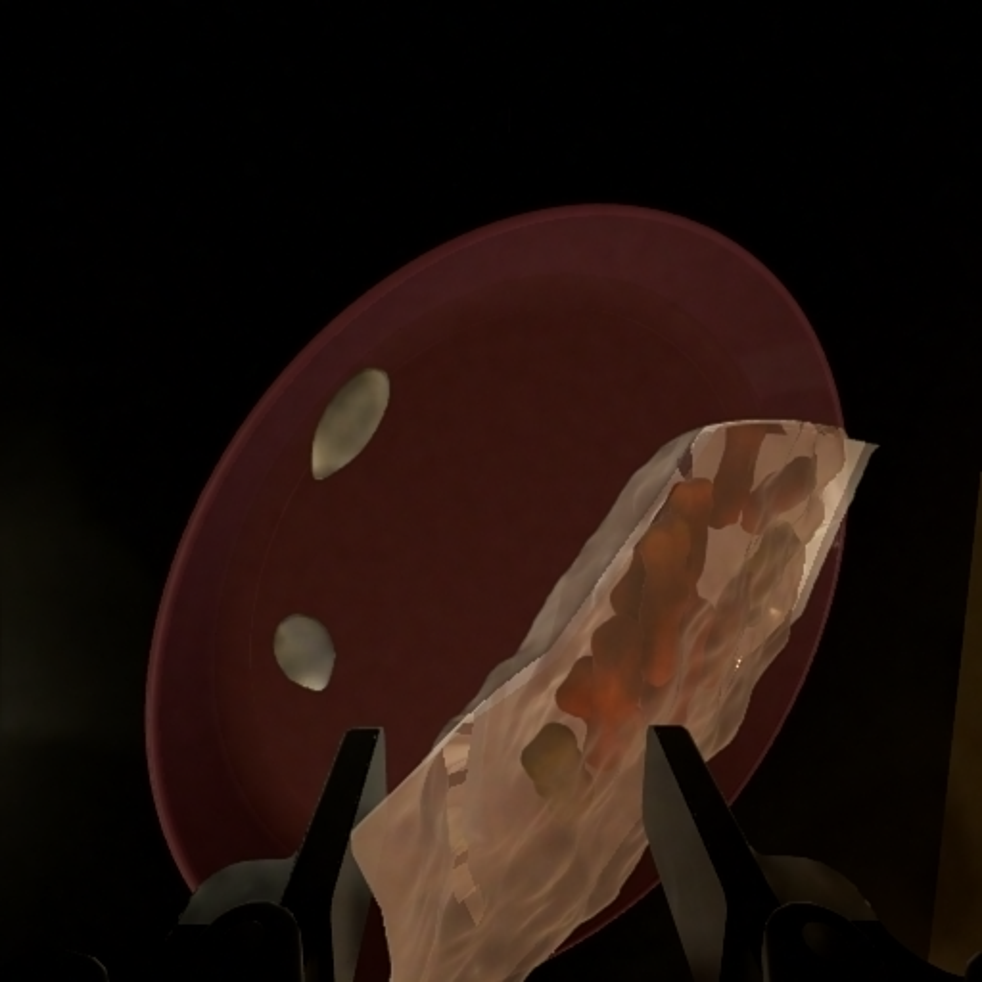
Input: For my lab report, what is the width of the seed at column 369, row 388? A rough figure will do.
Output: 1 cm.
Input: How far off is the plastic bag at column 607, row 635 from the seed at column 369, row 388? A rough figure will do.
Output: 6 cm.
